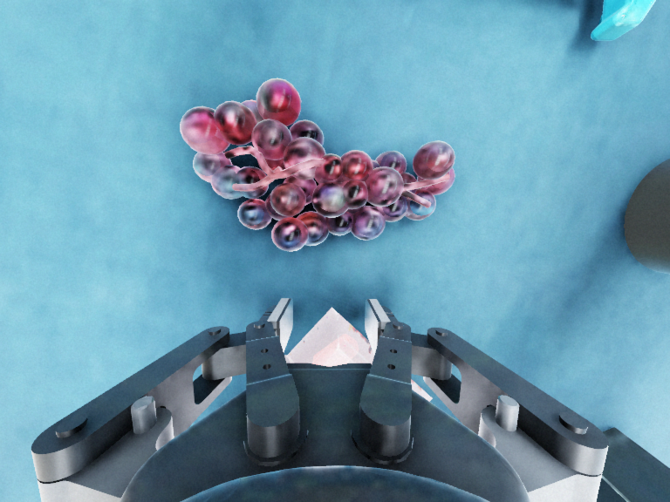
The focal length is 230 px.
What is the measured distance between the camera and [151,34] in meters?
0.134

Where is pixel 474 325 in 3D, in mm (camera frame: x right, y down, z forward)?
(102, 55, 166)

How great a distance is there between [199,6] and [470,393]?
23.8 cm

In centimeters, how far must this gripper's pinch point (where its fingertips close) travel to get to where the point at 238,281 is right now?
6.7

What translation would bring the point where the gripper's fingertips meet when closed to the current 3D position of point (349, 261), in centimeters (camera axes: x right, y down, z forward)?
(1.4, -3.5, 0.7)

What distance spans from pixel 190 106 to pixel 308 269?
126mm

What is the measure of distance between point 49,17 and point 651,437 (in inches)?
20.20

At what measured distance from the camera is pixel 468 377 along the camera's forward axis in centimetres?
8.1

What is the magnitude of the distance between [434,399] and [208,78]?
0.270m

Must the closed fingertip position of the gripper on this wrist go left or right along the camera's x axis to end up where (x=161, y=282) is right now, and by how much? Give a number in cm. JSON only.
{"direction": "left", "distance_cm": 11.5}

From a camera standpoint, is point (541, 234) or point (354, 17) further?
point (541, 234)

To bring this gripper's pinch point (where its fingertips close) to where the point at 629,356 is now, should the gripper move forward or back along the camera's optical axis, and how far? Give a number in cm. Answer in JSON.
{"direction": "forward", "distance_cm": 2.3}

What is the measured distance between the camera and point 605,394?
0.177 meters

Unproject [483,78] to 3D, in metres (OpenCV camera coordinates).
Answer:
(0.093, -0.108, 0.142)

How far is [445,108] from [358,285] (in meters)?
0.128

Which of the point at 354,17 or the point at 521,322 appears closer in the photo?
the point at 354,17

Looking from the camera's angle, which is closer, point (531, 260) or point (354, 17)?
point (354, 17)

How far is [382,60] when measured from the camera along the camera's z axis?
139mm

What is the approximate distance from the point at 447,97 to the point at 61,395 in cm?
34.0

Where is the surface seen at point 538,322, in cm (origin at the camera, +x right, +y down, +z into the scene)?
(15.0, 5.2, 16.7)

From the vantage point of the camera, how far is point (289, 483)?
0.074ft

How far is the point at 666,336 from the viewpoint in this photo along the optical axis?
6.73 inches

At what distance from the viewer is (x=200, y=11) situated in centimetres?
13.3

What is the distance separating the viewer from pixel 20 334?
0.520 ft

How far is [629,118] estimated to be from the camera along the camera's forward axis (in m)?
0.148
